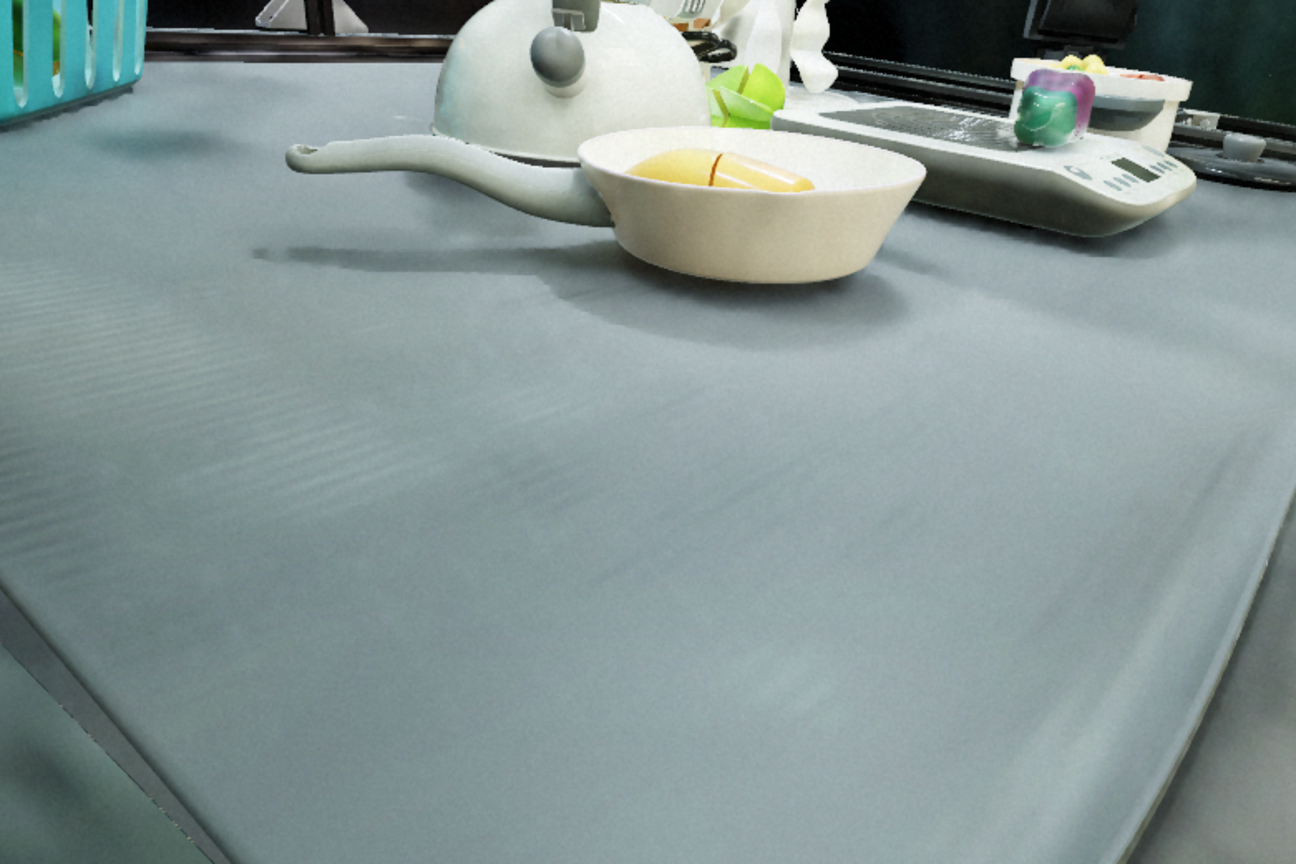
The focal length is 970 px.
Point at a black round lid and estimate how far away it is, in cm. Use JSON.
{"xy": [1242, 169], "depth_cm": 63.6}
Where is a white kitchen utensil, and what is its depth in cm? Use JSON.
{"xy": [807, 62], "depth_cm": 70.2}
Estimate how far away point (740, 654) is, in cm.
14.7
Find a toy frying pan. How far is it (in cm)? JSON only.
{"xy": [845, 181], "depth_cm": 36.8}
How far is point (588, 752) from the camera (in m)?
0.125
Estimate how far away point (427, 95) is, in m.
0.628
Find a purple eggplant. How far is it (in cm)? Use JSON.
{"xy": [1057, 111], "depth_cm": 43.4}
